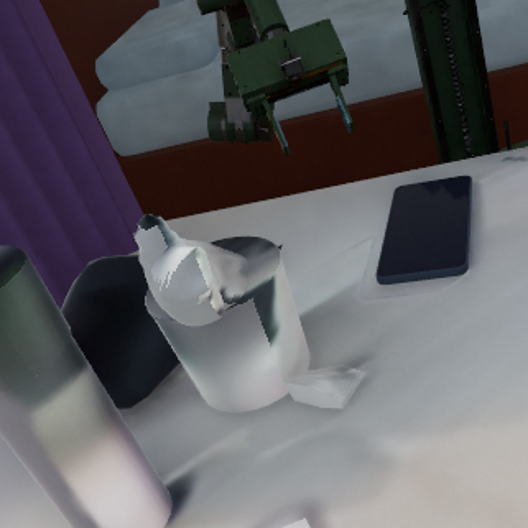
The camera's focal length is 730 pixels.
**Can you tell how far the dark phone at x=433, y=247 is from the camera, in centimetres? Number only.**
65.2

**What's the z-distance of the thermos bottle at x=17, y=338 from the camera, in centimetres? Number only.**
37.5

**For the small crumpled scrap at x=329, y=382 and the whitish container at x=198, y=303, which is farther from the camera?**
small crumpled scrap

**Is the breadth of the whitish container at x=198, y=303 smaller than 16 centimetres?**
yep

